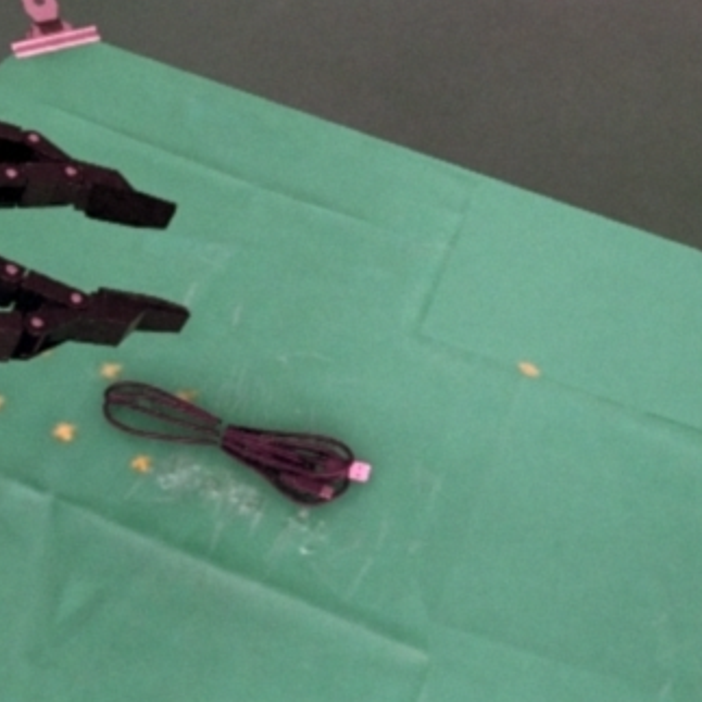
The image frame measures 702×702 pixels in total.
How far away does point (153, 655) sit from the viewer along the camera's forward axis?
0.608 meters

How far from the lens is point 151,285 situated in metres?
0.787

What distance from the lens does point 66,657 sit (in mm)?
603

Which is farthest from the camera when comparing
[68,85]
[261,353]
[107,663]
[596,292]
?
[68,85]

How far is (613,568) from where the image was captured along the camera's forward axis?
26.34 inches

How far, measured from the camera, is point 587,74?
2.198 m

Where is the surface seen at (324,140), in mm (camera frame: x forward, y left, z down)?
(913, 23, -189)

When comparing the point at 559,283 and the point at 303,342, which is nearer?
the point at 303,342

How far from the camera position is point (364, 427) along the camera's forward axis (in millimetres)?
723

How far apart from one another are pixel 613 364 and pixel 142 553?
38.1cm

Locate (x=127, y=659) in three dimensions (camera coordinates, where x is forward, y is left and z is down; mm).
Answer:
(605, 131, 182)

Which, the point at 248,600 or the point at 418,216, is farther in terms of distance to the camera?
the point at 418,216

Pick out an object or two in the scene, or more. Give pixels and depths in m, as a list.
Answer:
- bulldog clip [59,35]: 0.956 m
- black data cable [311,481]: 0.671 m

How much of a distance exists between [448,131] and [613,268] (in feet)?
4.066

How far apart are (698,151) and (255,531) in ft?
5.574

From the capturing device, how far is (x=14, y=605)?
24.43 inches

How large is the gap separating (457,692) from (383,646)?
5.3 centimetres

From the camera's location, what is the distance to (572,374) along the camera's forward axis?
2.527ft
